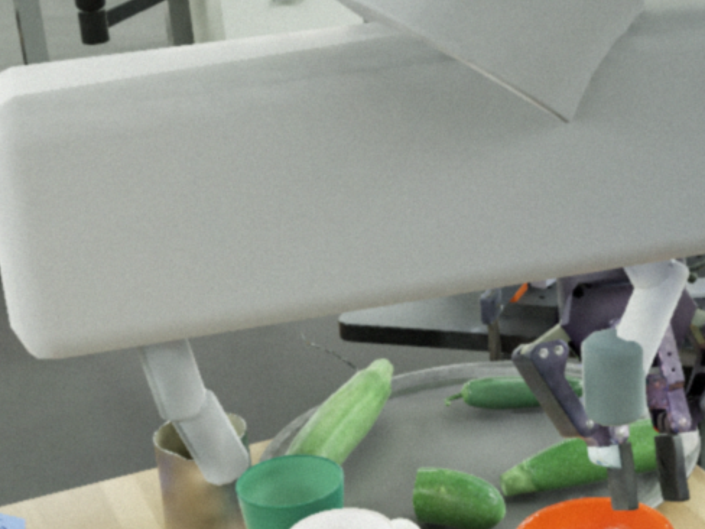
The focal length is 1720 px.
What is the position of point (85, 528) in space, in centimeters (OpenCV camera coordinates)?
(-20.5, 20.4, 133.7)

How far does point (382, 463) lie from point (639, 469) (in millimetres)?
211

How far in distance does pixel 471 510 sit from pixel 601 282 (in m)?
0.363

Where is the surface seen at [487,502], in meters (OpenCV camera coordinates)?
(0.098, 0.174, 1.245)

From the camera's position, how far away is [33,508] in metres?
1.375

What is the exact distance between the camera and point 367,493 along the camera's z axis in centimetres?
133.7

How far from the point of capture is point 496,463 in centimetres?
136.2

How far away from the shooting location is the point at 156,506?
135.7cm

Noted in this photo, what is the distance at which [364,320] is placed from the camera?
5.426ft

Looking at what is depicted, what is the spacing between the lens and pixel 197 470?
1246mm

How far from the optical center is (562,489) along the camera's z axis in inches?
51.67

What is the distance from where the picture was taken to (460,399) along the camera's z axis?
1.475 m

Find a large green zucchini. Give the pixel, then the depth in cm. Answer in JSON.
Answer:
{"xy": [341, 424], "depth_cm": 136.9}
